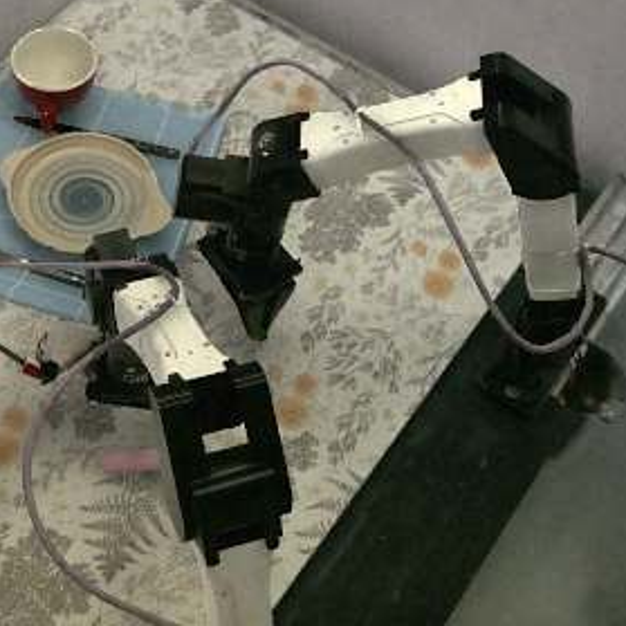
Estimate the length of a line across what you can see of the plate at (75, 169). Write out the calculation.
Physical size ≈ 18.8 cm
Opposite edges: (11, 215), (152, 168)
Size in pixels = √((152 − 11)² + (215 − 168)²) = 149 px
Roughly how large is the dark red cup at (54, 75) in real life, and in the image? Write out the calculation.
Physical size ≈ 11.8 cm
Opposite edges: (19, 40), (81, 102)
Size in pixels = √((81 − 19)² + (102 − 40)²) = 88 px
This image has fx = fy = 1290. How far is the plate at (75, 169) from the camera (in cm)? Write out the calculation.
Depth = focal length × physical size ÷ size in pixels = 1290 × 18.8 ÷ 149 = 162.8 cm
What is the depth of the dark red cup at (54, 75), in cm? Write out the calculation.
Depth = focal length × physical size ÷ size in pixels = 1290 × 11.8 ÷ 88 = 173.0 cm
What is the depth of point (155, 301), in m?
1.133
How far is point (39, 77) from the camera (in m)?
1.720
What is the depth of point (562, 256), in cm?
132.3
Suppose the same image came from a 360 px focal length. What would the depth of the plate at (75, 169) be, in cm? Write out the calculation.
Depth = focal length × physical size ÷ size in pixels = 360 × 18.8 ÷ 149 = 45.4 cm
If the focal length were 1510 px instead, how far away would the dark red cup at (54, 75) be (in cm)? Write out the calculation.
Depth = focal length × physical size ÷ size in pixels = 1510 × 11.8 ÷ 88 = 202.5 cm
